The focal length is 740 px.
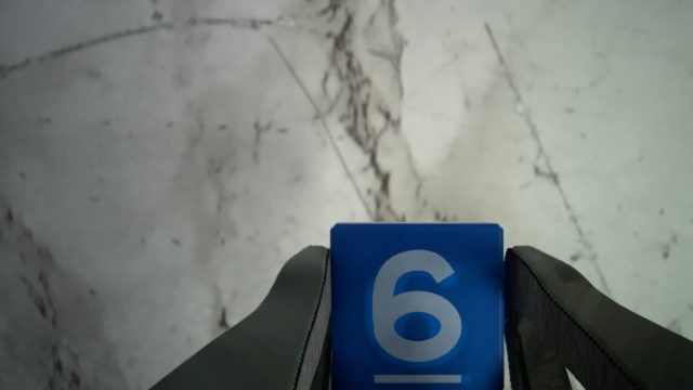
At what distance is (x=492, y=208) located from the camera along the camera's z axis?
19.3 cm

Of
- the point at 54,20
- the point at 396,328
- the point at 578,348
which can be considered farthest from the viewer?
the point at 54,20

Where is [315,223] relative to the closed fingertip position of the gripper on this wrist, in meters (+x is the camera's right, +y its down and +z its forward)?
(-0.020, -0.007, 0.055)

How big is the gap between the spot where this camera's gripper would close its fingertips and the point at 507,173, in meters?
0.06

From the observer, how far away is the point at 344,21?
18.6 cm

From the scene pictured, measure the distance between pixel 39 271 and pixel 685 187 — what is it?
0.558ft

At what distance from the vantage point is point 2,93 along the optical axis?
0.19m

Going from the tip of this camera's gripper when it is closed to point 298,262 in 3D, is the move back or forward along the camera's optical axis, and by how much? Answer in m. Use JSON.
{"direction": "back", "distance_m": 0.020}

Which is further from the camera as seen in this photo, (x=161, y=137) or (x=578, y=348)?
(x=161, y=137)

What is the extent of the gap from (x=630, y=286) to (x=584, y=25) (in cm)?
6.9

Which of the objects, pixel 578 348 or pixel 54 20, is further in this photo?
pixel 54 20

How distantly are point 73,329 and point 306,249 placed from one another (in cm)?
9.8

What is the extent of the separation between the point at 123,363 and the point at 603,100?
143mm

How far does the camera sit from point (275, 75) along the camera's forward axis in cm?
18.8

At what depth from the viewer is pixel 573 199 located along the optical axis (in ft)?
0.63

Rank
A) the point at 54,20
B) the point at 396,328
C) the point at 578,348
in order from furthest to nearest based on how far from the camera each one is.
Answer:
the point at 54,20 → the point at 396,328 → the point at 578,348

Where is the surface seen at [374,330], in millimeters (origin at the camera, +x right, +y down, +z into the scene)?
(5, 23, 127)

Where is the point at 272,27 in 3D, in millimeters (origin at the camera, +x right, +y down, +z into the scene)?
(-19, -42, 186)

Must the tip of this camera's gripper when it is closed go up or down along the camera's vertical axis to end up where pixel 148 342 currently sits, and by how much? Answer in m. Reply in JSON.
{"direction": "down", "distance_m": 0.025}

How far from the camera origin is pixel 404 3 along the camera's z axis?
7.29 inches

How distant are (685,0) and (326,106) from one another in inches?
3.69

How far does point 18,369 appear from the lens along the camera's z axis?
0.20m

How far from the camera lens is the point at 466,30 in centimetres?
18.6

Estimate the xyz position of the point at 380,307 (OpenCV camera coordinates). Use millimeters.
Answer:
(6, 19, 127)

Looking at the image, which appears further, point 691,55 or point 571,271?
point 691,55

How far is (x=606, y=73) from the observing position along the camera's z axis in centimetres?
18.8
